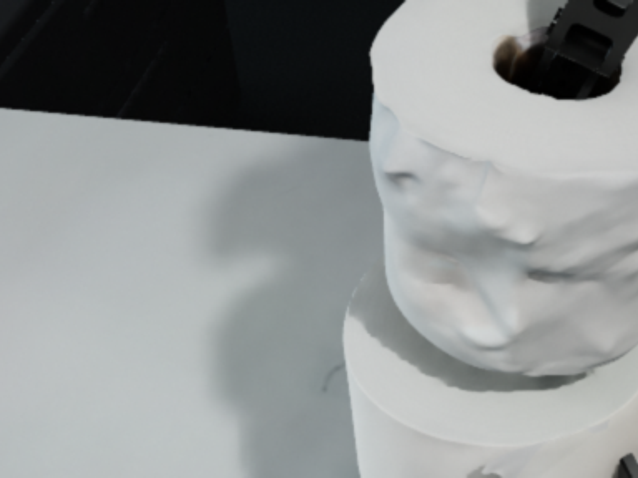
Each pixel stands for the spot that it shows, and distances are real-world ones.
Between the point at 602,181 and the point at 534,42, what's the distance? Reply in plain English.

About 85 millimetres.

Between the point at 392,52 and the point at 421,281, what's the distance? Reply in plain English.

About 85 millimetres.

Between the point at 157,351 and the point at 579,319, what's the distance? Reply in plain English.

About 529 millimetres.

